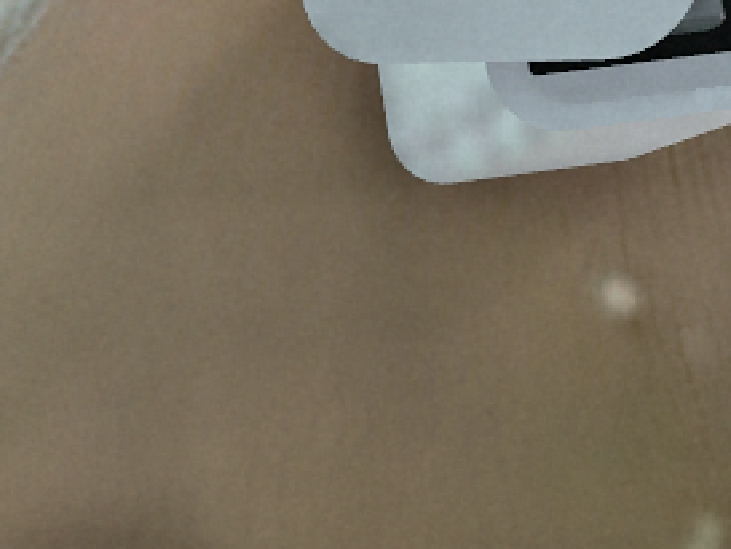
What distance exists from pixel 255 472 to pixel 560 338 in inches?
1.43

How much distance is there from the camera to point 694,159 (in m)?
0.137

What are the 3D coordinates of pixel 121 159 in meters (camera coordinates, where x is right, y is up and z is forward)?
(-0.026, 0.012, 0.121)

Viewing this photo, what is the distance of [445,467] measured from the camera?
0.128 m

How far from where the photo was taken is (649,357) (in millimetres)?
134

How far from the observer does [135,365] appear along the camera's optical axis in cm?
12.0

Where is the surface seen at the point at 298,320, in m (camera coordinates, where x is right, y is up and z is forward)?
(-0.007, -0.005, 0.125)

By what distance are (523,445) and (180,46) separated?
5.7 centimetres

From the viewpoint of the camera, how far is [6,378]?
117mm

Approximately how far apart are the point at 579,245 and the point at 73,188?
0.182 ft

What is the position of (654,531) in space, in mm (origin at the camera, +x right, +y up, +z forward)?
(30, -28, 133)

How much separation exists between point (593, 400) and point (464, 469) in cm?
1.6

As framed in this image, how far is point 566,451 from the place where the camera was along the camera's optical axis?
0.430ft

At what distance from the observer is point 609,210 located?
5.28 inches

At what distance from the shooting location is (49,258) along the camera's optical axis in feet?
0.389

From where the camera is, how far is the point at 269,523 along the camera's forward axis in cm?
12.2

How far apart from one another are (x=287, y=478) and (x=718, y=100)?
5.6 cm

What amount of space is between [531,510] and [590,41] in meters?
0.059
